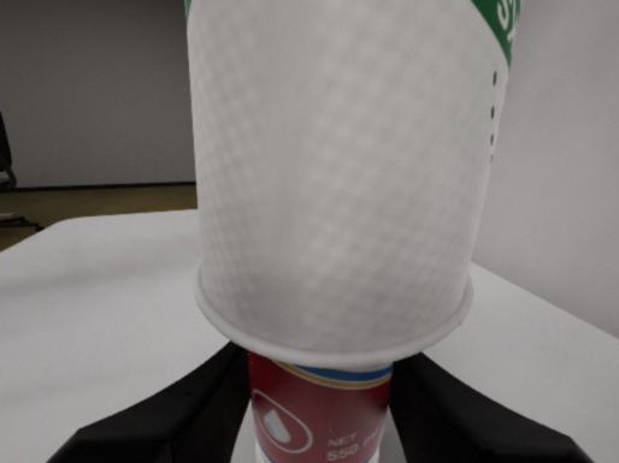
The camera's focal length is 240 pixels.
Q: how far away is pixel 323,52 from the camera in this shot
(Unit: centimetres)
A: 3.1 centimetres.
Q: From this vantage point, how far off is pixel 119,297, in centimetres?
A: 24.5 centimetres.
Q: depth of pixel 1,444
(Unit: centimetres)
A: 13.0 centimetres.
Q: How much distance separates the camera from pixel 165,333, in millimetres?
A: 200 millimetres.
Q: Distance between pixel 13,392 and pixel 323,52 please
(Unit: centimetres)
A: 25.7 centimetres.
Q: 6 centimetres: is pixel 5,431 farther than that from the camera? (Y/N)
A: Y.
